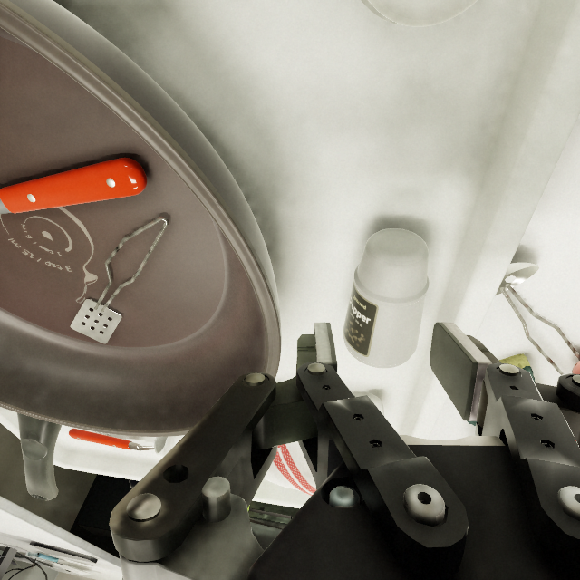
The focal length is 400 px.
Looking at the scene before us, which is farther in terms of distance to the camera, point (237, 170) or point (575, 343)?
point (575, 343)

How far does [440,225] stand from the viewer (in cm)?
19.5

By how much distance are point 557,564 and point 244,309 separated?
0.200 m

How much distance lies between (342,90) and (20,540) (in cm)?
195.3

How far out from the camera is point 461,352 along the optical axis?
0.136 metres

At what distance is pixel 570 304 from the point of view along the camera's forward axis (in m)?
0.223

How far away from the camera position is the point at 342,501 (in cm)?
7.7

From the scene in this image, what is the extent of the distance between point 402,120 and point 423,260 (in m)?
0.060

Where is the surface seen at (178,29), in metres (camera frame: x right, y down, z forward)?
(-0.043, -0.100, 0.153)

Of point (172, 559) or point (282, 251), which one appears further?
point (282, 251)

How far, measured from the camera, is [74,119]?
0.601 ft

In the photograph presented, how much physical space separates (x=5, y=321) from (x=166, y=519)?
321mm

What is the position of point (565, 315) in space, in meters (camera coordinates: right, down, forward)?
(0.159, 0.015, 0.230)

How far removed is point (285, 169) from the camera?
18.8 cm

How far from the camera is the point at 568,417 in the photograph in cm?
11.1

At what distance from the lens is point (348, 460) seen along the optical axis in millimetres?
82

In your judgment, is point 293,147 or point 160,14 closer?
point 160,14
